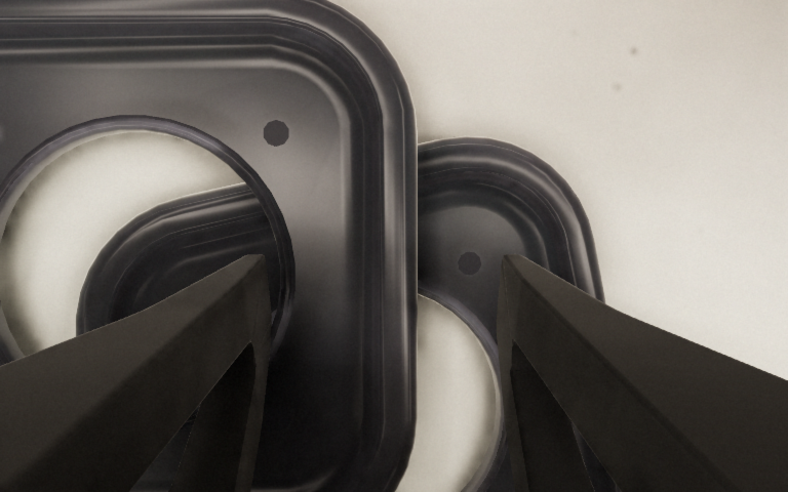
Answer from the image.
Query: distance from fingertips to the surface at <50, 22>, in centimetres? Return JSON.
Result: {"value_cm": 6.5}
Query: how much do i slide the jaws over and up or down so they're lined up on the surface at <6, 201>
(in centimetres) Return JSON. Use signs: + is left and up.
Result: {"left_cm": 5.9, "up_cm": 1.1}
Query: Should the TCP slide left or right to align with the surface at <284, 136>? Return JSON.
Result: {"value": "left"}
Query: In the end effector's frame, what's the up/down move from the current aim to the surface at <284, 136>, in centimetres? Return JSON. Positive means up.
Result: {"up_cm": 2.0}
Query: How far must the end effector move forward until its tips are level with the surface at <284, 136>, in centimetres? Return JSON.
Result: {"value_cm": 1.3}
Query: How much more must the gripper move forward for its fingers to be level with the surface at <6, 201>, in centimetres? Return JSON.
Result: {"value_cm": 0.8}
